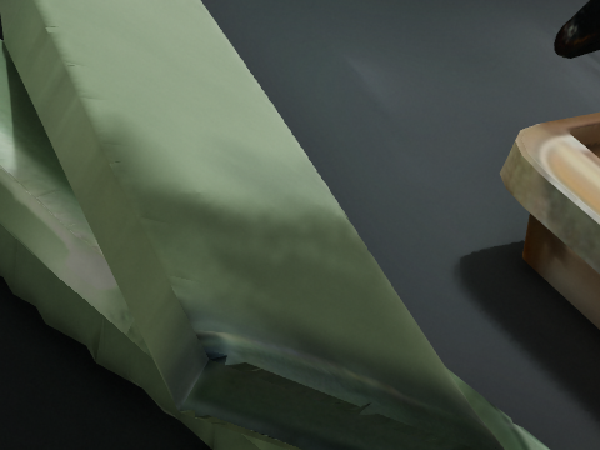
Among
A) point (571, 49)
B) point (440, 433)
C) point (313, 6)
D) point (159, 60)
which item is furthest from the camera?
point (313, 6)

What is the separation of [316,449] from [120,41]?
0.468ft

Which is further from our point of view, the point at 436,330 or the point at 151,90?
the point at 436,330

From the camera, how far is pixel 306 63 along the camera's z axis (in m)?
0.482

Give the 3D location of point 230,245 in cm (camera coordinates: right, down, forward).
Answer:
(-1.2, 0.4, 24.1)

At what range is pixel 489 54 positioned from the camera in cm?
54.6

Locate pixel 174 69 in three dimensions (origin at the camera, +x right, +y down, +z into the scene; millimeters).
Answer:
(-29, -37, 329)

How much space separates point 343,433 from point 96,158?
8.1 cm

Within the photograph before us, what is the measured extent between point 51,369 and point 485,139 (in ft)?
0.719

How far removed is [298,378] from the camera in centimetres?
20.9

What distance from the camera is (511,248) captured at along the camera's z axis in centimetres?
42.7

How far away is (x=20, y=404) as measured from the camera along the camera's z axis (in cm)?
29.7

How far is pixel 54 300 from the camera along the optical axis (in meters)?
0.312

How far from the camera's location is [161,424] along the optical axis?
12.10 inches

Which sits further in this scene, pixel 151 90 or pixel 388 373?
pixel 151 90

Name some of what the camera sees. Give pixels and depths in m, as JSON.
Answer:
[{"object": "long green bar", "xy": [295, 301], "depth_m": 0.232}]

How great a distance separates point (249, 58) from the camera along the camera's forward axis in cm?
47.0
